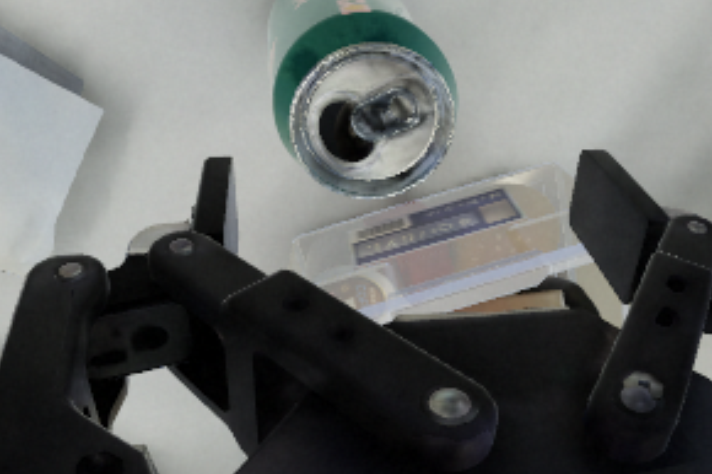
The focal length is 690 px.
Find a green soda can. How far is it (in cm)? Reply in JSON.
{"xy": [371, 84], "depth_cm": 21.2}
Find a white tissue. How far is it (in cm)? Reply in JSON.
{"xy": [8, 114], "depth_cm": 29.3}
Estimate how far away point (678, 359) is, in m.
0.08
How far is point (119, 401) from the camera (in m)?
0.12
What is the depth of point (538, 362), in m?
0.09
